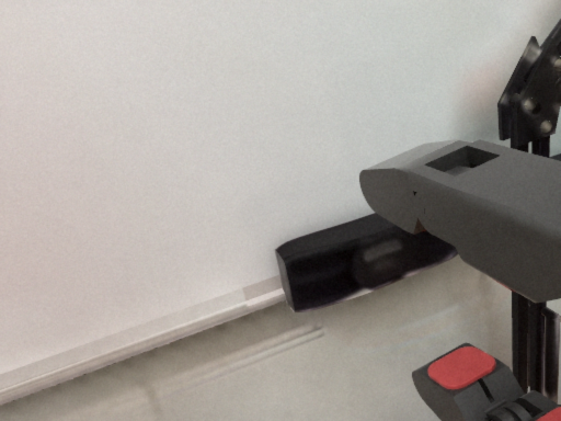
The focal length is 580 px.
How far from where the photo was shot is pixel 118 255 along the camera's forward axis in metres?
0.393

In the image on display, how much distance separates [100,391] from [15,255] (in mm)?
139

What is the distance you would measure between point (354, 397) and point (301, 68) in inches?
12.33

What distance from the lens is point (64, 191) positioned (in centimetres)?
36.6

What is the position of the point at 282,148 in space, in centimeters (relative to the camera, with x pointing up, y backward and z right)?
(4.3, -40.7, 0.1)

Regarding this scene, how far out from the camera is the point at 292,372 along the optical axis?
1.663 ft

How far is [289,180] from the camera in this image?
1.369 ft

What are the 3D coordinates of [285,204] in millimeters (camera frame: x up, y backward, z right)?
(4, -423, 4)

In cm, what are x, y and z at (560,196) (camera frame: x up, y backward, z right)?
(0.5, -20.1, 9.6)

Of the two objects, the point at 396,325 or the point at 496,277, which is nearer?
the point at 496,277

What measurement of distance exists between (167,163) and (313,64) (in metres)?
0.119

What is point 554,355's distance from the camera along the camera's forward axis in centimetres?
44.1

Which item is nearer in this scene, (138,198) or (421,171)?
(421,171)

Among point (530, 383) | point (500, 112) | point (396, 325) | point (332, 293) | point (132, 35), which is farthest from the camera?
point (396, 325)

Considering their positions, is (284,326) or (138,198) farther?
(284,326)

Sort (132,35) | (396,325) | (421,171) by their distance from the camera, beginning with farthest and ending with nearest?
(396,325) > (132,35) > (421,171)

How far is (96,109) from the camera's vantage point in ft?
1.167

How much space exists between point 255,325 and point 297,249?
0.094m

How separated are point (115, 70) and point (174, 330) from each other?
18.7cm

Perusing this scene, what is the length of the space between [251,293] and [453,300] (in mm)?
212

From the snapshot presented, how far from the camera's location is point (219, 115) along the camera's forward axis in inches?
15.09

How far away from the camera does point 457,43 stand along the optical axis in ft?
1.396

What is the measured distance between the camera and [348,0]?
1.268ft
